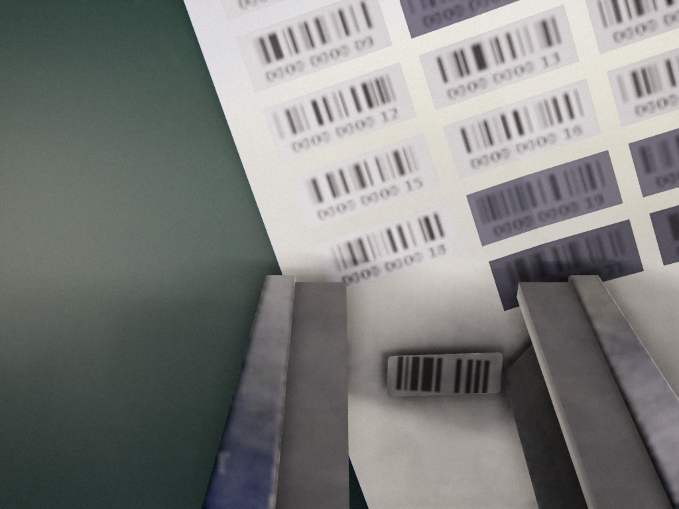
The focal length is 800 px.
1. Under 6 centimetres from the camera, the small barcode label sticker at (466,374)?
Nope.
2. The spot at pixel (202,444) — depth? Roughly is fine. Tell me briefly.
The spot at pixel (202,444) sits about 13 centimetres away.
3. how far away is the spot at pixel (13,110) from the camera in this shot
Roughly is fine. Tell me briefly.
The depth is 13 centimetres.
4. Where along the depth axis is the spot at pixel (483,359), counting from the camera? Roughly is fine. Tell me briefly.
Roughly 13 centimetres.
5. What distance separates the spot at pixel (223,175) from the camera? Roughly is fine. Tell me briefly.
13 centimetres or so.
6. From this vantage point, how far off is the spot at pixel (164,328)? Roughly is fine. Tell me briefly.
Estimated at 13 centimetres.
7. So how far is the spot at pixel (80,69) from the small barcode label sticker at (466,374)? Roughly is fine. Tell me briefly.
About 8 centimetres.
